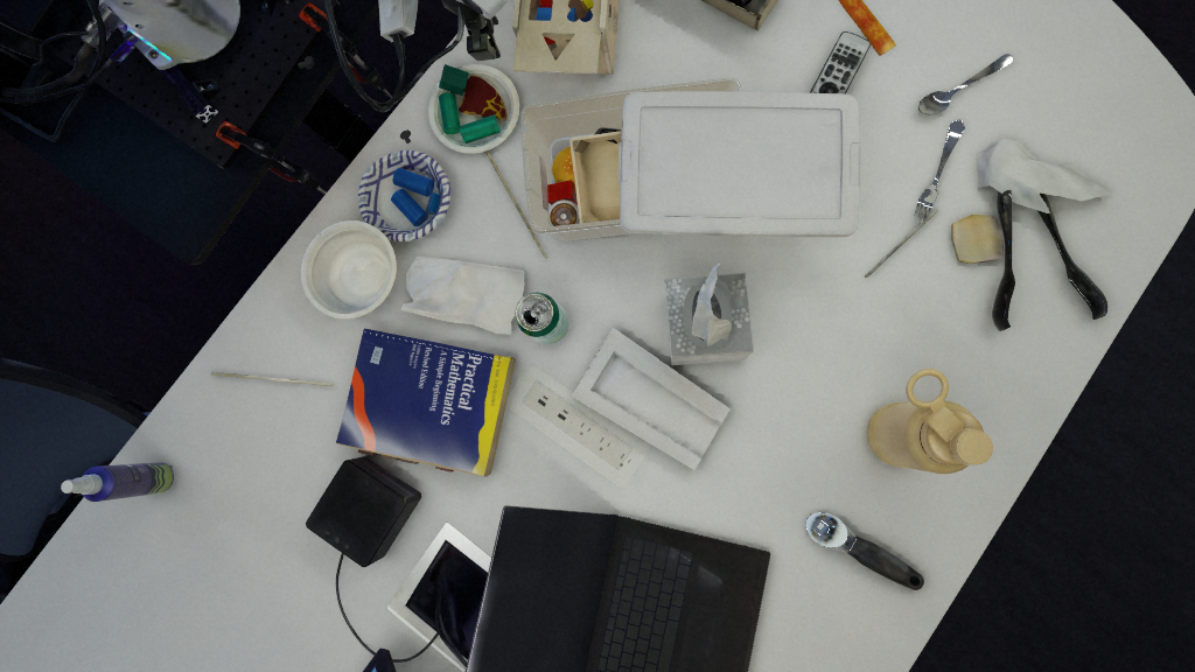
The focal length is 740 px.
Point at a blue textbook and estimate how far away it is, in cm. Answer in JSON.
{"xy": [430, 392], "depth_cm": 113.4}
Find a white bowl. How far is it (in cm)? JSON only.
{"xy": [337, 258], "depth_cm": 121.2}
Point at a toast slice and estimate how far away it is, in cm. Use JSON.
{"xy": [970, 232], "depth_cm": 110.8}
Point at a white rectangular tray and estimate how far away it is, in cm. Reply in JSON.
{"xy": [635, 382], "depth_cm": 113.5}
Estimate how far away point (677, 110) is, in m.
1.058
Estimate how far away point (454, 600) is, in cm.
113.6
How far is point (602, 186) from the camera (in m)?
1.154
